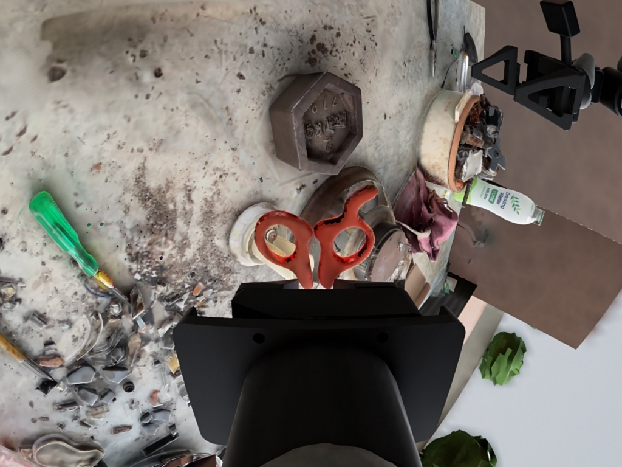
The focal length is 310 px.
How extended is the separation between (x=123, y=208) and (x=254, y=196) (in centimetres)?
13.5

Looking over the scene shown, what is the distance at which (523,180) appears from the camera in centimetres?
158.0

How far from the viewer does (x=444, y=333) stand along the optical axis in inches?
3.74

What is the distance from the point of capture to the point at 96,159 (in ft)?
0.61

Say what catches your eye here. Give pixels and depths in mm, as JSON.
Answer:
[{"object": "cream pot", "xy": [445, 117], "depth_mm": 478}, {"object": "green screwdriver", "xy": [42, 205], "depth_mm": 152}, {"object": "dark brown hexagonal weight", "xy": [310, 141], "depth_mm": 296}, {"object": "white green bottle", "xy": [517, 211], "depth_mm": 664}, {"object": "orange handled scissors", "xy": [322, 228], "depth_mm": 165}, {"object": "pink cloth", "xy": [430, 216], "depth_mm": 543}]

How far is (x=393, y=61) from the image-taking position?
390 millimetres

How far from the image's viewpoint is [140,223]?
0.23 metres

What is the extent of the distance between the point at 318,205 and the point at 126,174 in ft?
0.75

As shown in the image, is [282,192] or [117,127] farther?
[282,192]

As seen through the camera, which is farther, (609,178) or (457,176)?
(609,178)

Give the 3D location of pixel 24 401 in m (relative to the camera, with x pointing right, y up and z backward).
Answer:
(-0.281, -0.164, -0.177)

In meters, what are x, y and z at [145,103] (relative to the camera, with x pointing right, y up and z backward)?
(-0.125, 0.098, -0.196)

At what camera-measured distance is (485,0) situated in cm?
118.7

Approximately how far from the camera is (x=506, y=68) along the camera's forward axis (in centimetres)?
30.3

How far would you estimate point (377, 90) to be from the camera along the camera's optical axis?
39.0 cm

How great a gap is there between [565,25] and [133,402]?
2.122ft

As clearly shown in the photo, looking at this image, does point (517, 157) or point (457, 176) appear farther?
point (517, 157)

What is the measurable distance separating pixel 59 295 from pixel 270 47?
11.33 inches
